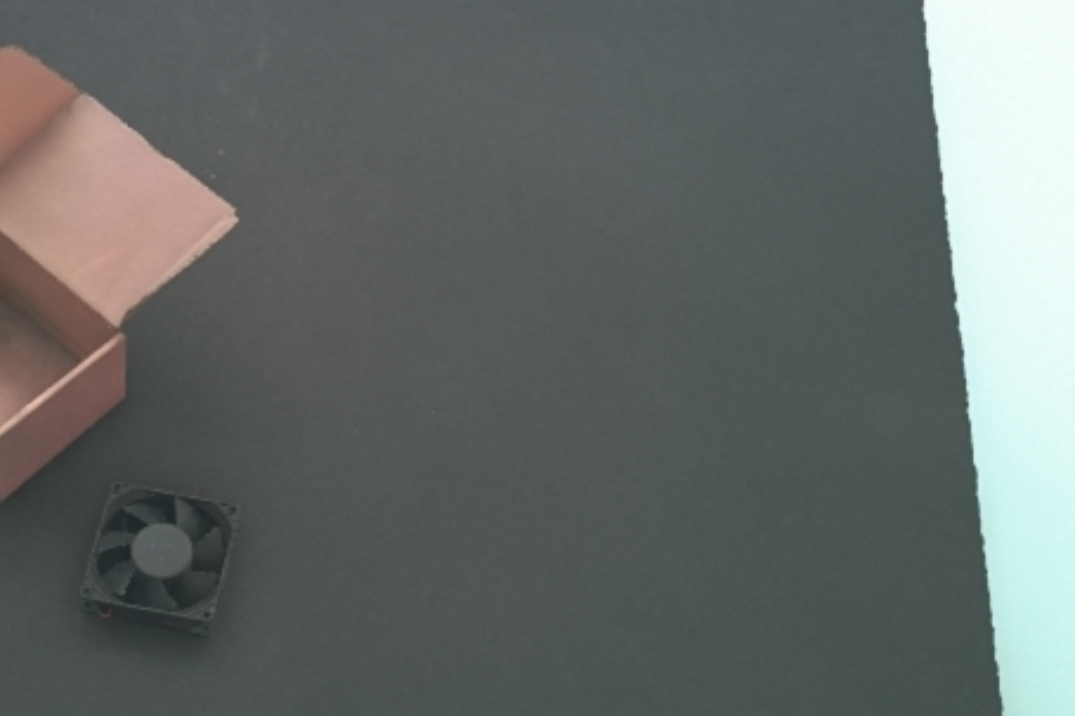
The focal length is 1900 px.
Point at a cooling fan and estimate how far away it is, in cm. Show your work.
Position in the image: (190, 570)
Edge pixels: (94, 540), (226, 573)
Size in the image = sqrt((226 - 94)^2 + (573 - 540)^2) = 136 px
Physical size: about 9.4 cm
Depth = focal length * physical size / size in the image = 1900 * 9.4 / 136 = 131.3 cm
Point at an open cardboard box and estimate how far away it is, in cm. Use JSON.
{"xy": [69, 194], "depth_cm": 137.8}
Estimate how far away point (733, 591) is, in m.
1.345
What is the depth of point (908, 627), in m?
1.339
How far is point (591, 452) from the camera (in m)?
1.401
